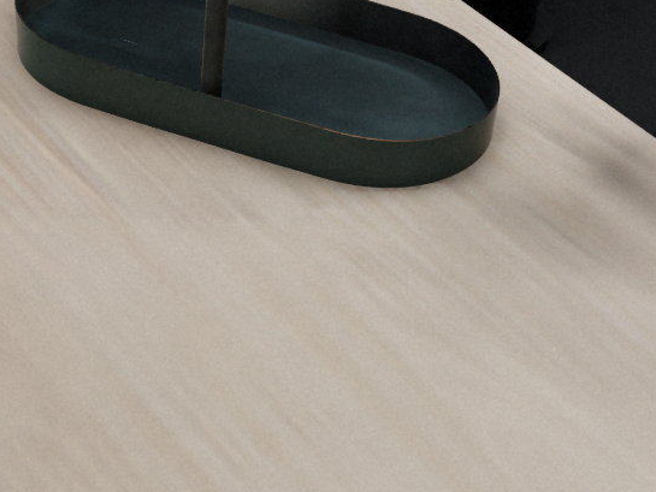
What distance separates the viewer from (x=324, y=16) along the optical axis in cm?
94.8

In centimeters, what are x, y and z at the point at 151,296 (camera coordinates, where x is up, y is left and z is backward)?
(-2.5, 8.8, -74.0)

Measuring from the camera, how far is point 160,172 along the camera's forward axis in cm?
82.1

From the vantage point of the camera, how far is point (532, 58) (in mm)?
956

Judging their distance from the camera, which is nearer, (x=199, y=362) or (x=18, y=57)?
(x=199, y=362)

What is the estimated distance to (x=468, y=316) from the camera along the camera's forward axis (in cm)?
75.0

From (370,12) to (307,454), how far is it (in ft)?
1.19

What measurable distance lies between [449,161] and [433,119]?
60mm

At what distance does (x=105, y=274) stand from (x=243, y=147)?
128 millimetres

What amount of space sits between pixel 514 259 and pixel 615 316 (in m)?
0.06

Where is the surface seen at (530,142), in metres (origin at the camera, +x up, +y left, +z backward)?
(0.062, -0.120, -0.880)

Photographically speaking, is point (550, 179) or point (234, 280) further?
point (550, 179)

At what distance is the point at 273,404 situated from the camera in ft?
2.26

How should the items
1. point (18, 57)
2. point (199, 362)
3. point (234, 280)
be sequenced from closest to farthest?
point (199, 362), point (234, 280), point (18, 57)

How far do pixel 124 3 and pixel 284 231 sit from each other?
24.5 centimetres

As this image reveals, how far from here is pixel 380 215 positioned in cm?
80.9

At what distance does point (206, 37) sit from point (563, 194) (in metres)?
0.22

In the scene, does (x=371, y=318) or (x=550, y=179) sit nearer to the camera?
(x=371, y=318)

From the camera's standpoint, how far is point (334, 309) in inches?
29.33

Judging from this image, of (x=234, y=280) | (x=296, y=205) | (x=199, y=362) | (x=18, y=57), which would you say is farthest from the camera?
(x=18, y=57)

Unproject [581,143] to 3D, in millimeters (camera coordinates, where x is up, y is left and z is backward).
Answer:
(61, -152, -884)

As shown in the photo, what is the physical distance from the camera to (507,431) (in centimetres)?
68.9

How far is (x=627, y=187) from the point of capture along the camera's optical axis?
0.85m
